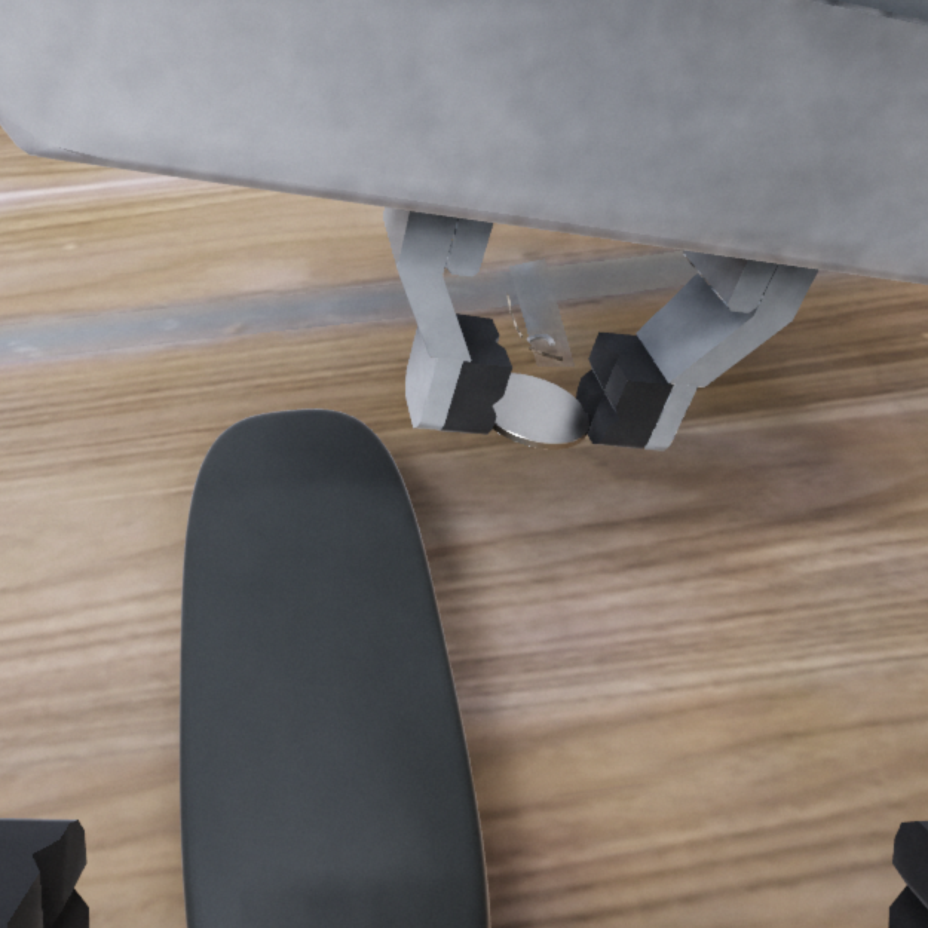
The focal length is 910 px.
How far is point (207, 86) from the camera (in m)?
0.120
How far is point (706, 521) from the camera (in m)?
0.252
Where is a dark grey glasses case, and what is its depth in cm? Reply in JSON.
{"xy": [345, 646], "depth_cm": 18.9}
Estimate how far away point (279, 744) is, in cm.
17.6
